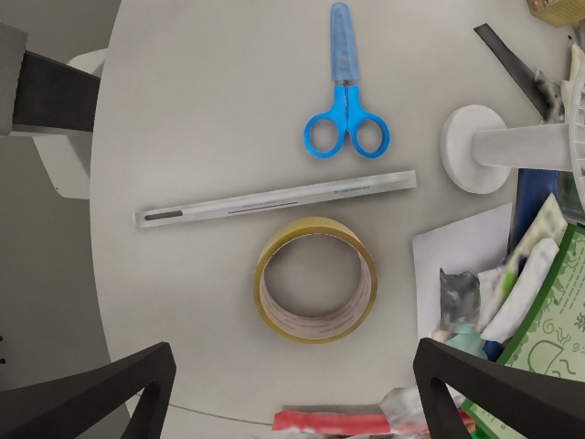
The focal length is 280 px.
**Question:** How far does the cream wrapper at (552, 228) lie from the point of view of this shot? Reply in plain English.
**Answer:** Somewhere near 17.2 centimetres.

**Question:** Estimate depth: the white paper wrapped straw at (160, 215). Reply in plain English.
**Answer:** 19.3 centimetres.

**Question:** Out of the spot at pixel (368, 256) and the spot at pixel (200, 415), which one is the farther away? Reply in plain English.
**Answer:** The spot at pixel (200, 415), I'd say.

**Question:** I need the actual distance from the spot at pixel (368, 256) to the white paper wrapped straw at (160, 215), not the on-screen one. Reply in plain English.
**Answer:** approx 15.2 centimetres

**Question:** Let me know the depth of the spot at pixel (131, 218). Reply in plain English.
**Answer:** Depth: 20.5 centimetres.

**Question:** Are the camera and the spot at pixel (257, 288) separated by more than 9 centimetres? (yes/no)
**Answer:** Yes

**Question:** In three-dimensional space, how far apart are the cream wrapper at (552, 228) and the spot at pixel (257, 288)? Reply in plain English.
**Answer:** Best guess: 25.9 centimetres.

